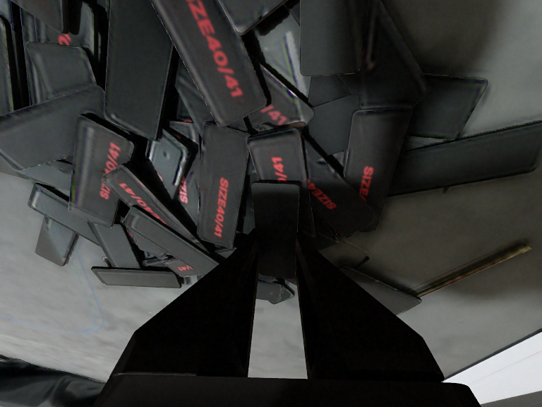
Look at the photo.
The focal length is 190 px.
**Question:** ok so the black label located at (x=279, y=238) and the spot at pixel (x=49, y=214), which one is further away from the camera in this shot
**Answer:** spot at pixel (x=49, y=214)

**Question:** Determine whether the spot at pixel (x=261, y=32) or the spot at pixel (x=6, y=285) is closer to the camera.
**Answer:** spot at pixel (x=261, y=32)

**Question:** Let me check the distance from the spot at pixel (x=267, y=122) to the spot at pixel (x=6, y=285). In cm, please. Leave out the unit.
**Answer:** 32.5

**Question:** What distance is the spot at pixel (x=267, y=122) from the camera at (cm)? Leave out the unit.
**Answer:** 8.6

